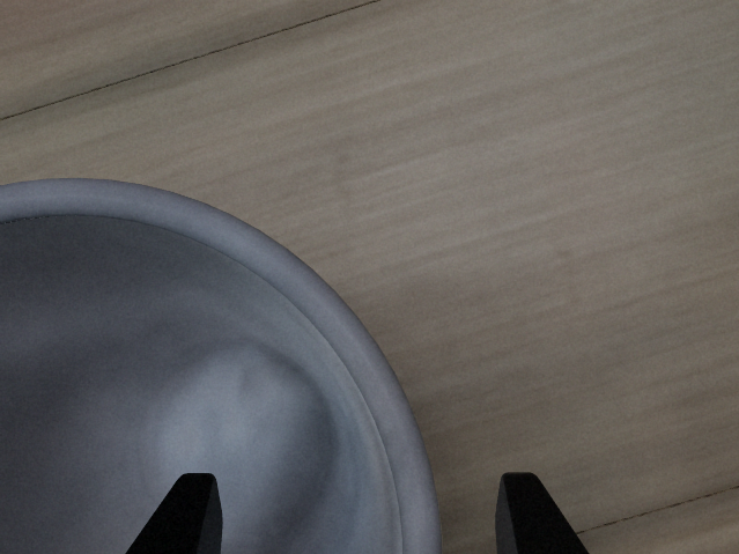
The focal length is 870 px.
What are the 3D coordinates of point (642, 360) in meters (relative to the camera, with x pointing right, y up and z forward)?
(0.072, -0.022, 0.231)

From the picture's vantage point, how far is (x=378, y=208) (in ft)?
0.780

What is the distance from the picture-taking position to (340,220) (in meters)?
0.238

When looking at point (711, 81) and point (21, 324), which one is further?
point (711, 81)

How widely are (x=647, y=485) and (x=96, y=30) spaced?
19.5cm

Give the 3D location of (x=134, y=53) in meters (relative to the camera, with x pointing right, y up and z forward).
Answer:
(-0.066, 0.063, 0.245)

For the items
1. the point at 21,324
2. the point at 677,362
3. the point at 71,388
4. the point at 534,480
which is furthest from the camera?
the point at 677,362

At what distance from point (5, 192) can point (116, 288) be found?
0.047 meters

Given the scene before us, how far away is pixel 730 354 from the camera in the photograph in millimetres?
230

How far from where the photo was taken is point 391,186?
0.238m

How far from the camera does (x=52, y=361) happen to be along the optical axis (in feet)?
0.596

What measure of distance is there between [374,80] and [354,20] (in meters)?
0.018

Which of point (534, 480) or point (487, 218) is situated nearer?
point (534, 480)

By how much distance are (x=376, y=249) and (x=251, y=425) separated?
0.189 feet

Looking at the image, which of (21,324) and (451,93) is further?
(451,93)

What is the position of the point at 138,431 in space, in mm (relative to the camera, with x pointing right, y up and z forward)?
(-61, -41, 229)

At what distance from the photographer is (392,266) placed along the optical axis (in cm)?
23.7

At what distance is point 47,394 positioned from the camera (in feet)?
0.616

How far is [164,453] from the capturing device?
23.1 cm

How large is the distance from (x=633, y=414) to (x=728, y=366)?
1.10 inches

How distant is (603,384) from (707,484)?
0.037 metres

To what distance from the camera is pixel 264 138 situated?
0.790 ft

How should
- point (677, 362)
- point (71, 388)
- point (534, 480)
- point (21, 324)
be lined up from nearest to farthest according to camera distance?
point (534, 480) → point (21, 324) → point (71, 388) → point (677, 362)
